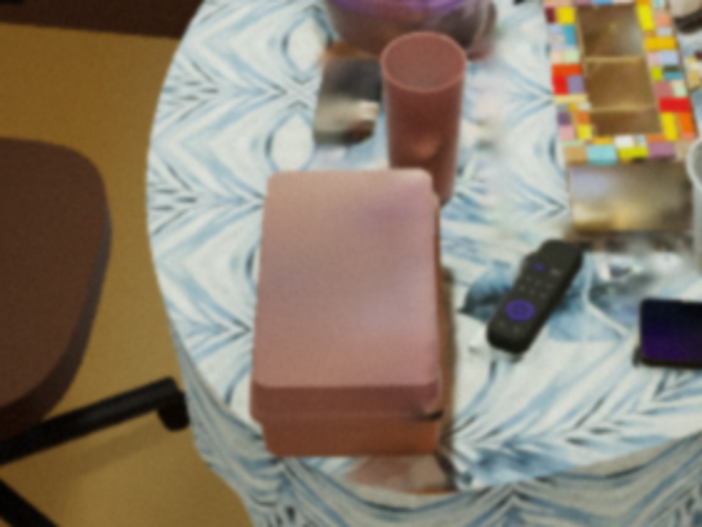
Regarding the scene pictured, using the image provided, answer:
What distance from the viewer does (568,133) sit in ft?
4.818

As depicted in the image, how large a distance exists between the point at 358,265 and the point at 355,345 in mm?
92

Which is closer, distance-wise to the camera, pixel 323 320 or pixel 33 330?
pixel 323 320

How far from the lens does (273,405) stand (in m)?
1.273

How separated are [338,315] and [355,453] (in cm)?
11.2

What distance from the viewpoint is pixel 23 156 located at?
81.17 inches

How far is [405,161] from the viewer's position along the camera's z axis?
1.480 m

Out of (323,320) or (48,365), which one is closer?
(323,320)

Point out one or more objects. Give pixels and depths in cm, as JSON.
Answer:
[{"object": "dark case", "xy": [343, 91], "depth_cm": 163.6}, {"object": "pink tumbler", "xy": [420, 118], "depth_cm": 143.8}, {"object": "pink box", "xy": [316, 330], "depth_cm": 130.3}, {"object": "mosaic wooden box", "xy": [618, 76], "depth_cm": 159.3}, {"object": "black remote control", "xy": [538, 288], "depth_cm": 142.2}]

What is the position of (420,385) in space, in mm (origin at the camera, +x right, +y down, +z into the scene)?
(54, 95, 1256)

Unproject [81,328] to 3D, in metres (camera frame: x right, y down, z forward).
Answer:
(-0.305, 0.074, 1.860)

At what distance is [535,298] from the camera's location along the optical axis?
1.413 metres

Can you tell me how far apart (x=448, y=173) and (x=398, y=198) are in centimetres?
10.0

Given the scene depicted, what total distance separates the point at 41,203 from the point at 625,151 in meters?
0.831

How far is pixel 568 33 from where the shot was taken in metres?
1.586

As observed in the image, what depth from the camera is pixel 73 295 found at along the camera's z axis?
187.6cm

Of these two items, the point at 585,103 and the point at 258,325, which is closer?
the point at 258,325

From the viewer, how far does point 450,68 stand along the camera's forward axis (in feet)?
4.873
